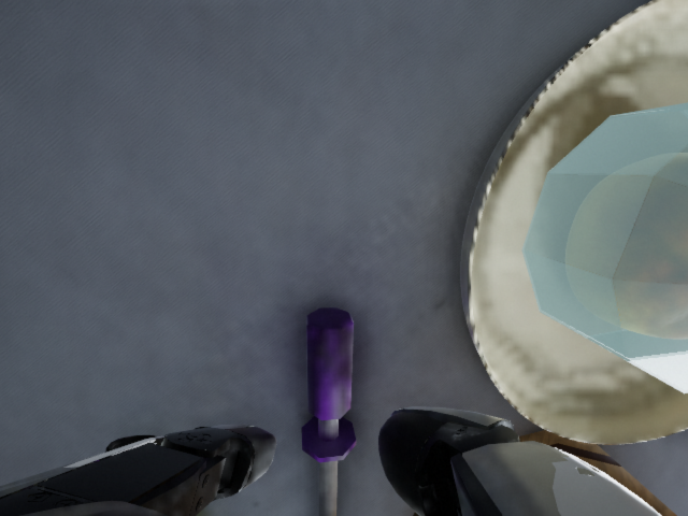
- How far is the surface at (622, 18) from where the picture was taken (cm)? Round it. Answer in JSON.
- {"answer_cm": 11}
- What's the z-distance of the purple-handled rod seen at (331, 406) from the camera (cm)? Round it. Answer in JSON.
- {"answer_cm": 14}
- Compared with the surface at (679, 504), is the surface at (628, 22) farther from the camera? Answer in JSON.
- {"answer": false}
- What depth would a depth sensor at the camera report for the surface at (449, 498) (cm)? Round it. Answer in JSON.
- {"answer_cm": 9}
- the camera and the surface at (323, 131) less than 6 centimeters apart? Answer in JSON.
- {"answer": false}
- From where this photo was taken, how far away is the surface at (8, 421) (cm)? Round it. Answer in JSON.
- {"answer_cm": 14}
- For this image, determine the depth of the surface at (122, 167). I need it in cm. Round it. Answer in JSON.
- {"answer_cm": 13}
